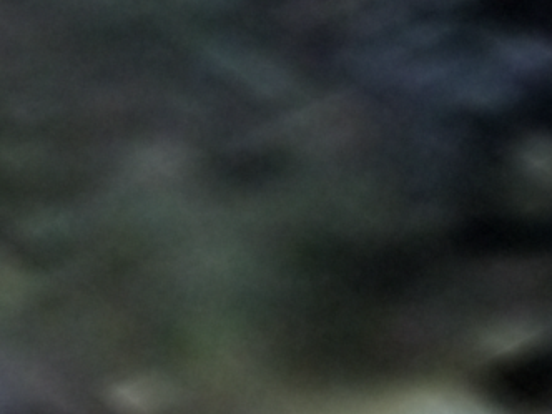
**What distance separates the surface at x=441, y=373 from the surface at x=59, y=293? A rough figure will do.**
0.05 meters.

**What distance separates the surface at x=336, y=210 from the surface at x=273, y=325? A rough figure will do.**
0.02 meters.

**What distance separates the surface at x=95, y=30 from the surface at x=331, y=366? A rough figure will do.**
0.07 meters.

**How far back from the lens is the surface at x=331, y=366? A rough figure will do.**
0.52 meters.

